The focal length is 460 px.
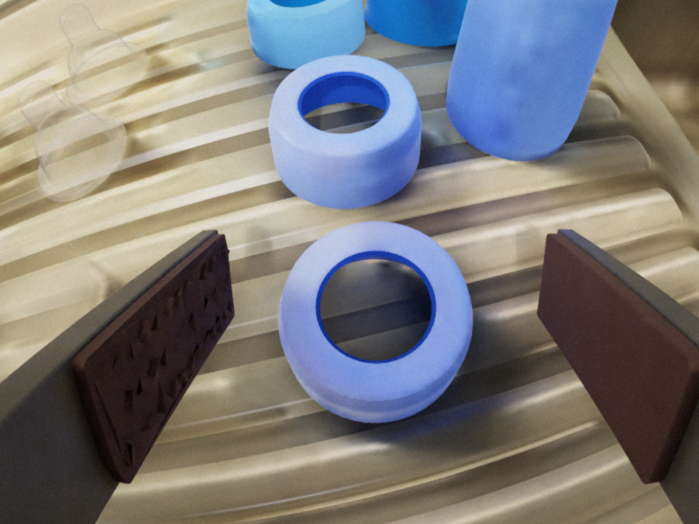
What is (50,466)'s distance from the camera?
1.54 inches

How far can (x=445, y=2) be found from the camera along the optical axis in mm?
140

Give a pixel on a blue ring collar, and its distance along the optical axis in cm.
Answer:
[336,382], 8.6 cm

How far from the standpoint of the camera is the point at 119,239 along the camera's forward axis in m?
0.132

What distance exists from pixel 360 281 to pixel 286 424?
0.134 ft

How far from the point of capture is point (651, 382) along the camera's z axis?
0.048m

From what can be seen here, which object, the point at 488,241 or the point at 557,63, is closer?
the point at 557,63

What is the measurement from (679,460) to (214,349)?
10.5cm

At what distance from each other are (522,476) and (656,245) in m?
0.082

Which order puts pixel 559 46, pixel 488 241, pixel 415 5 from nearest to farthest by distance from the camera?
1. pixel 559 46
2. pixel 488 241
3. pixel 415 5

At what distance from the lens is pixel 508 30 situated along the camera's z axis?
9.6cm

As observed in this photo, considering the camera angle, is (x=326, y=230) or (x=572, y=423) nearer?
(x=572, y=423)

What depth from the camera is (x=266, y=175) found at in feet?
0.448

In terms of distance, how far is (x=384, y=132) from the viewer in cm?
11.2

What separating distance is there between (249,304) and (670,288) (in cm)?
12.0

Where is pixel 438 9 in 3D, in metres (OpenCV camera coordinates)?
(0.030, -0.089, 0.143)

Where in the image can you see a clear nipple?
(92, 79)

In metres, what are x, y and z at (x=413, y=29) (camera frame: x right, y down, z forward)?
(0.023, -0.085, 0.152)

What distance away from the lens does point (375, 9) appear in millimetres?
155
